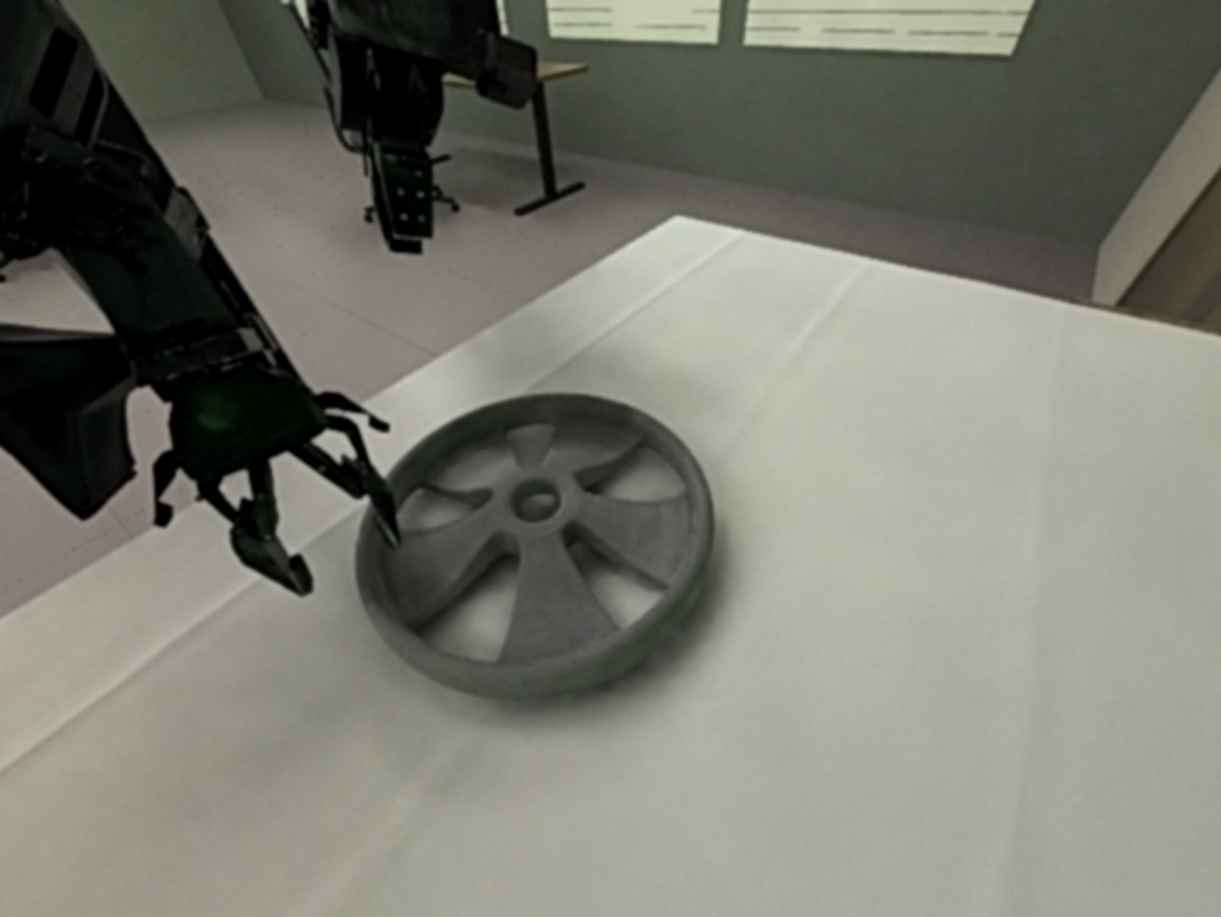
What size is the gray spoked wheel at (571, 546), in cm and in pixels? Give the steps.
Physical span ≈ 27.6 cm
Endpoints: (356, 546), (712, 546)
Apparent span = 712 - 356 = 356 px
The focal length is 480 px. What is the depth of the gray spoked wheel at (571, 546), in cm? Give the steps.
Distance = focal length * physical span / apparent span = 480 * 27.6 / 356 = 37.2 cm
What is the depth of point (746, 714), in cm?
32.1
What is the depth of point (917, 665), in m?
0.34
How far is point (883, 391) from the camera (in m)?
0.55
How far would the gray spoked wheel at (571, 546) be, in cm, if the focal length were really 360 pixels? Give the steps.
Distance = focal length * physical span / apparent span = 360 * 27.6 / 356 = 27.9 cm
